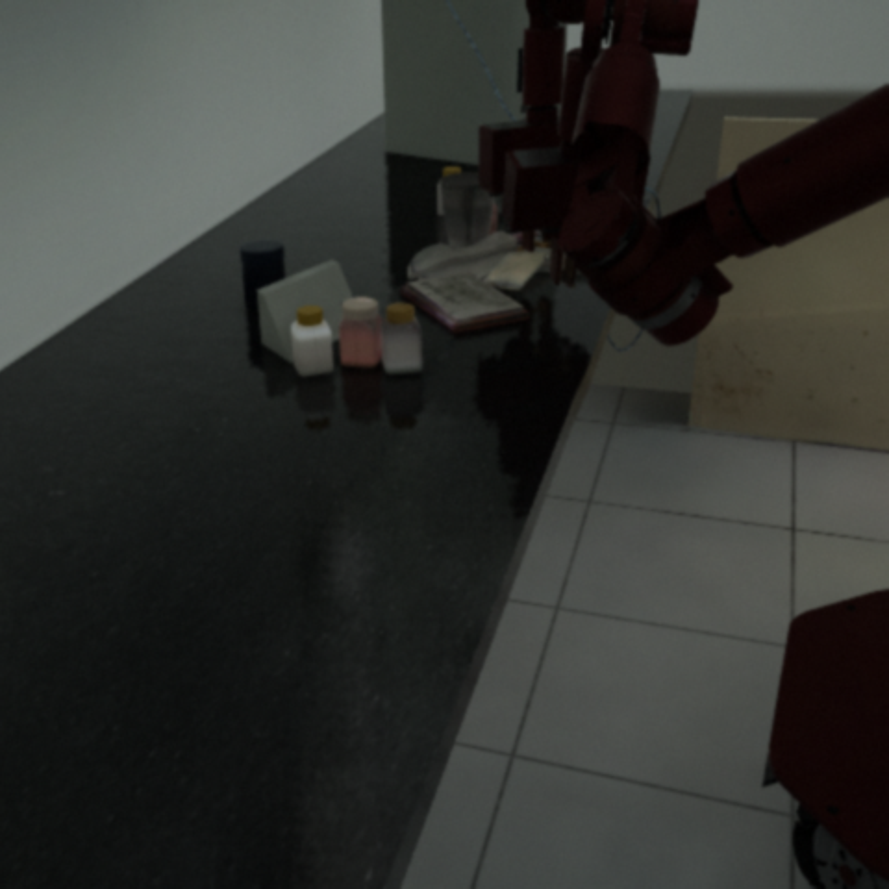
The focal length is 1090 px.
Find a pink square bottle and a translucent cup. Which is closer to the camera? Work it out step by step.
Pink square bottle: at (358, 341), depth: about 113.8 cm
Translucent cup: at (473, 226), depth: about 142.9 cm
Depths: 113.8 < 142.9
Closer to the camera: pink square bottle
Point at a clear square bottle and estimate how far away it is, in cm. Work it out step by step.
Position in the image: (402, 338)
Edges: (400, 324), (400, 373)
Span in pixels = 373 - 324 = 49 px
True span: about 5.2 cm
Depth = focal length * true span / span in pixels = 1090 * 5.2 / 49 = 115.7 cm
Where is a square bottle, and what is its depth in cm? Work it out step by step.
Position in the image: (304, 358)
Edges: (310, 326), (314, 375)
Span in pixels = sqrt((314 - 310)^2 + (375 - 326)^2) = 49 px
True span: about 5.3 cm
Depth = focal length * true span / span in pixels = 1090 * 5.3 / 49 = 117.9 cm
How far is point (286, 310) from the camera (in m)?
1.199
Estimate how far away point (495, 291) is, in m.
1.292
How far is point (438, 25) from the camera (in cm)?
184.3
